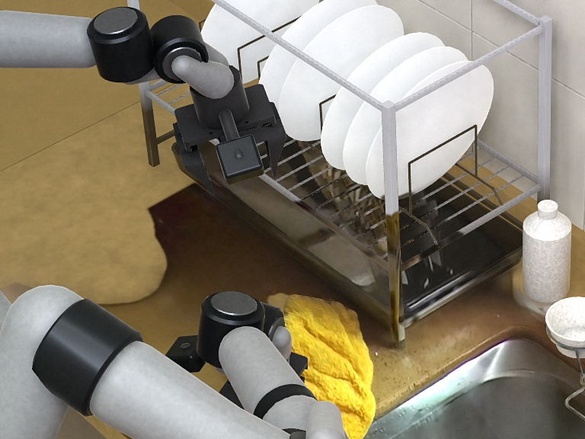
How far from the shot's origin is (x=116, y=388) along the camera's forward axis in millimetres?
1803

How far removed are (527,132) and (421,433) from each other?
400mm

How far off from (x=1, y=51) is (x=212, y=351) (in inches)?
16.13

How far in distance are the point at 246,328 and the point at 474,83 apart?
1.789 feet

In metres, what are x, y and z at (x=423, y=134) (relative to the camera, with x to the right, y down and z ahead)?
(0.152, -0.098, 2.415)

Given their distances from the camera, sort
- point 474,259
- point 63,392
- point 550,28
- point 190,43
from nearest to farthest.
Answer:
point 63,392
point 190,43
point 550,28
point 474,259

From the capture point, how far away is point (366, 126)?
2.424 meters

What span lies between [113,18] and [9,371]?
1.578ft

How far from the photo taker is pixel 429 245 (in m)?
2.642

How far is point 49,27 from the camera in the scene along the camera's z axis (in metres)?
2.190

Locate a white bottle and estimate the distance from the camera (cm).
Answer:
(544, 248), 249.3 cm

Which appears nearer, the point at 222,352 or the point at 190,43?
the point at 222,352

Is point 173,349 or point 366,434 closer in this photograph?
point 173,349

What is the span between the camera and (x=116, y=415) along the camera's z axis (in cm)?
181.1

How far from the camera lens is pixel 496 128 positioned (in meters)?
2.624

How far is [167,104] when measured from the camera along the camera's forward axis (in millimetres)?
2708

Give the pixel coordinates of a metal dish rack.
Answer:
[395,267]

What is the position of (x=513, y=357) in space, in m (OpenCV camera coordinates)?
(0.266, 0.166, 2.515)

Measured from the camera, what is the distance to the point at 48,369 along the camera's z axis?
182.0 centimetres
